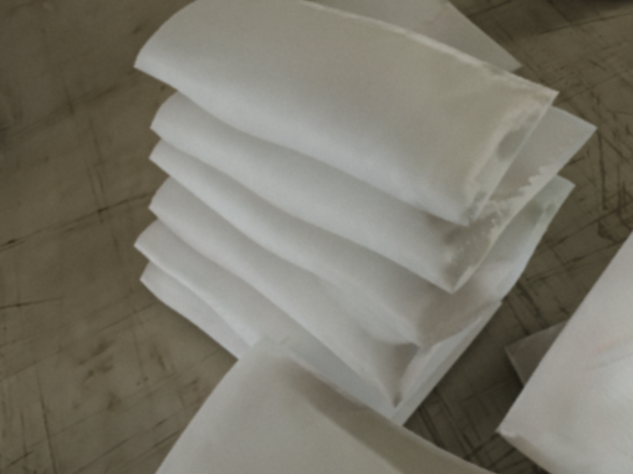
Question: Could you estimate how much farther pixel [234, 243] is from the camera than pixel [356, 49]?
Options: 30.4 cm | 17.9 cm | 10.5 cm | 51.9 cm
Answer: 10.5 cm

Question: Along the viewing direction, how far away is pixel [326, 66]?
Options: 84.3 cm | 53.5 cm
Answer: 53.5 cm

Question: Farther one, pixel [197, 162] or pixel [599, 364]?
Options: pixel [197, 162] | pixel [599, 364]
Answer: pixel [197, 162]

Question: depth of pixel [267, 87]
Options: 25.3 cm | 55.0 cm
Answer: 55.0 cm

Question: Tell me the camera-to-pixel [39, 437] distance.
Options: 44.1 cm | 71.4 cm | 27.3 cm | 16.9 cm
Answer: 71.4 cm

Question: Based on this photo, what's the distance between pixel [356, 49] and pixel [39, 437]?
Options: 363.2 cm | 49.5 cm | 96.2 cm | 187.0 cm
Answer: 49.5 cm

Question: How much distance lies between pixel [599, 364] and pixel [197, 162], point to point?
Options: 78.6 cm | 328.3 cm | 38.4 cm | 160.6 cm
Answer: 38.4 cm

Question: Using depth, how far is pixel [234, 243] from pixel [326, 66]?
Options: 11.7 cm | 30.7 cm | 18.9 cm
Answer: 18.9 cm

